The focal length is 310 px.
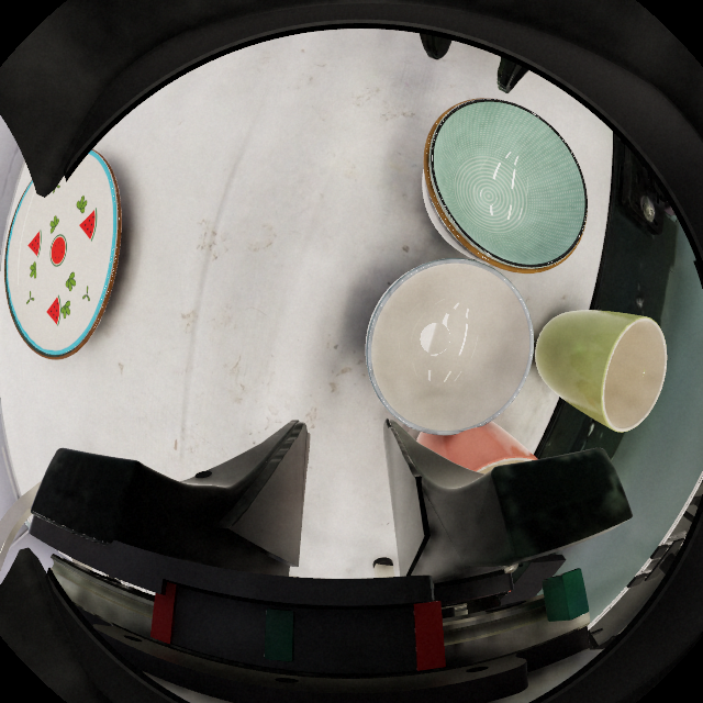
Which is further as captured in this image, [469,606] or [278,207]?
[469,606]

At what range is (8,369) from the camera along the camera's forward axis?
24.3cm

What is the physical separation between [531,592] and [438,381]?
0.385 m

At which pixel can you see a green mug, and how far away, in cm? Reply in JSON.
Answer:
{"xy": [620, 354], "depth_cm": 19.8}

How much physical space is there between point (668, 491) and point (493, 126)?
0.620 metres

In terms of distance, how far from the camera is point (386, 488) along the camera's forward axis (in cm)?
27.1

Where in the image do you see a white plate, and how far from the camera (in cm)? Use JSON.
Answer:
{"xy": [49, 283], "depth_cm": 20.8}

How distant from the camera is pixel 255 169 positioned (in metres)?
0.215

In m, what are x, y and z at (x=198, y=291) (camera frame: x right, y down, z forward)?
(-0.127, -0.050, 0.234)

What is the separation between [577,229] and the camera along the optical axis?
0.156 m

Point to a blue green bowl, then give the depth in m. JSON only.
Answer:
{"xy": [494, 203], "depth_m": 0.194}

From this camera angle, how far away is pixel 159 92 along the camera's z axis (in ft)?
0.629

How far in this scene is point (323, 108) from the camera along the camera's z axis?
20.5cm

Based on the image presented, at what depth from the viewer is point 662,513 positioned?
1.015ft

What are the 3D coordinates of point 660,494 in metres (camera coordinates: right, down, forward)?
(0.522, 0.242, 0.298)

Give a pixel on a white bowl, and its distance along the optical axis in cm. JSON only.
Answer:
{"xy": [471, 360], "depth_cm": 23.4}

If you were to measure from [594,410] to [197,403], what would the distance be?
314 millimetres

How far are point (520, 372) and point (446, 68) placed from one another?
0.917ft

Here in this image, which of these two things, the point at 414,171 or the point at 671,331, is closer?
the point at 414,171

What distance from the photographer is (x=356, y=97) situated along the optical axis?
203mm
